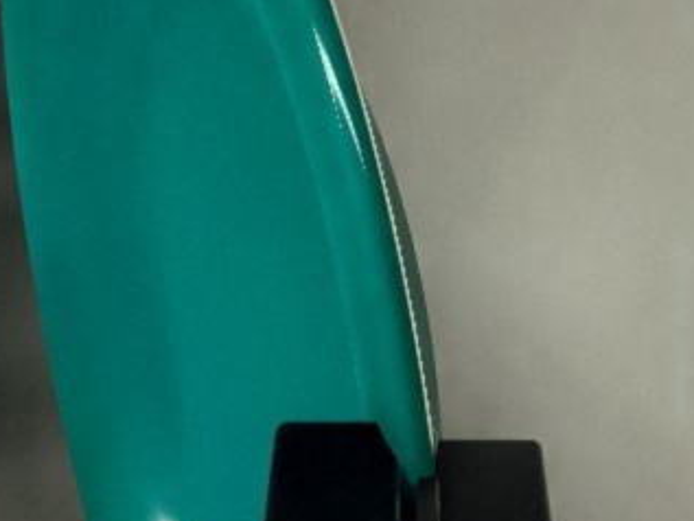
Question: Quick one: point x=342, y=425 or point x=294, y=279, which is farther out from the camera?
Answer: Point x=294, y=279.

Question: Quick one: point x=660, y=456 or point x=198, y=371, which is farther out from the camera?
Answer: Point x=660, y=456.

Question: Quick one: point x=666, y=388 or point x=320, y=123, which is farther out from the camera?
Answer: Point x=666, y=388.

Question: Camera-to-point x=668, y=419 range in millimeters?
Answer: 312 mm.

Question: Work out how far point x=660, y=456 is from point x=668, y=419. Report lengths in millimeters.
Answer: 8 mm.

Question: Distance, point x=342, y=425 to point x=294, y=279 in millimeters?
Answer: 32 mm.

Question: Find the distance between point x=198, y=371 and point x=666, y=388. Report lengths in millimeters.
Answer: 160 mm.

